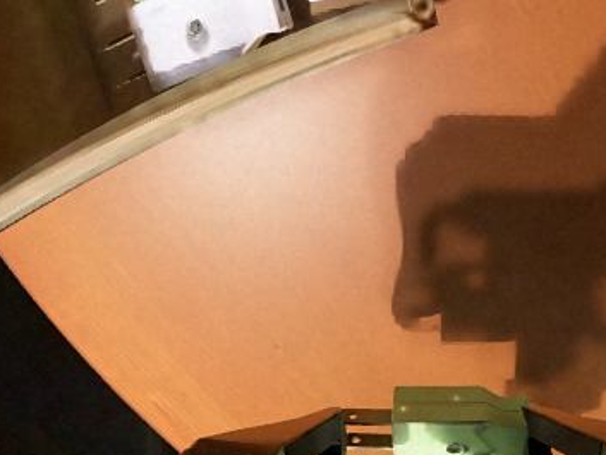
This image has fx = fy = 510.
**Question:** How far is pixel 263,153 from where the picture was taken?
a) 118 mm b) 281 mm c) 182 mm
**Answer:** c

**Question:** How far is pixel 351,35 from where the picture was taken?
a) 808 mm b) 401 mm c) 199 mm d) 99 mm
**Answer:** d

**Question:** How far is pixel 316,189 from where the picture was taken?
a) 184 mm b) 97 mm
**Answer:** a

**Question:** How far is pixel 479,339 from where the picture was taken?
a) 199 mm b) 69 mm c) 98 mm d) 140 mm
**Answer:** a

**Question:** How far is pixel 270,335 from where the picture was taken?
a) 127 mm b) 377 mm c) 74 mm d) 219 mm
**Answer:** d

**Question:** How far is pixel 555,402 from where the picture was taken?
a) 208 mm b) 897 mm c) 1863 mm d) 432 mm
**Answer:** a

